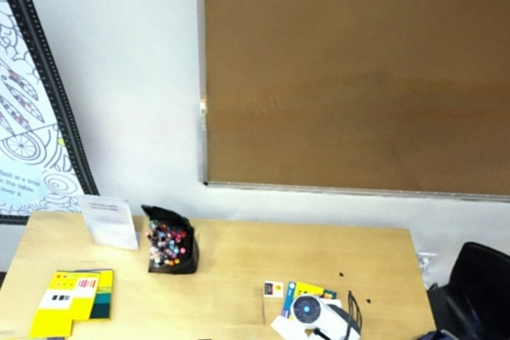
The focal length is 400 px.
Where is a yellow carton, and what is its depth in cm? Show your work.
Location: (57, 314)
Endpoints: (56, 336), (74, 271)
Span in pixels = √((74 − 56)² + (336 − 271)²) = 67 px
Physical span ≈ 23.5 cm
Distance from the camera = focal length × physical span ÷ span in pixels = 400 × 23.5 ÷ 67 = 140.3 cm
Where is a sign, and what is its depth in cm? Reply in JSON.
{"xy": [99, 214], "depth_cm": 138.9}
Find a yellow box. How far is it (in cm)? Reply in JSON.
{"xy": [98, 313], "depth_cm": 135.5}
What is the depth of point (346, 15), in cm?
95.3
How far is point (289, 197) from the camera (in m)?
1.53
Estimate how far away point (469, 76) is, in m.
1.06
